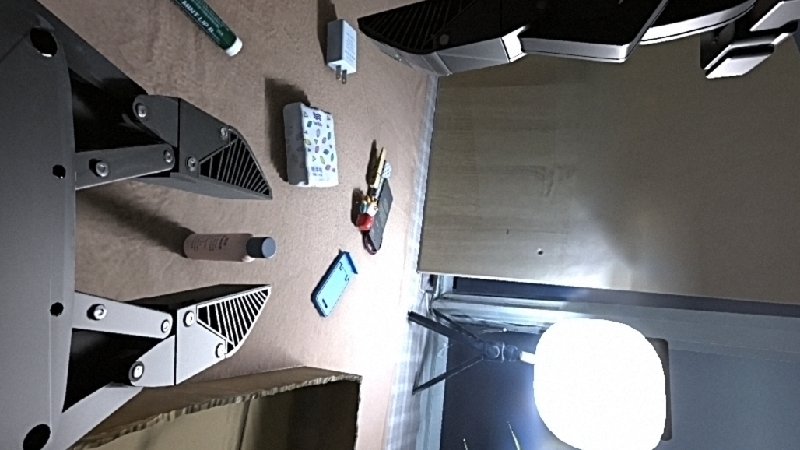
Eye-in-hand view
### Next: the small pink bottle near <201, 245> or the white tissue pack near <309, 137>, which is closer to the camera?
the small pink bottle

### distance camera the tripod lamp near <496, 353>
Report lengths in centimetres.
about 63.7 cm

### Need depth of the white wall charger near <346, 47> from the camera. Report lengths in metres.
about 0.442 m

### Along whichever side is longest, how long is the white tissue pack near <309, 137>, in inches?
about 3.1 in

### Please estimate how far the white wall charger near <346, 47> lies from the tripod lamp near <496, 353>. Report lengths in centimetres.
about 50.7 cm

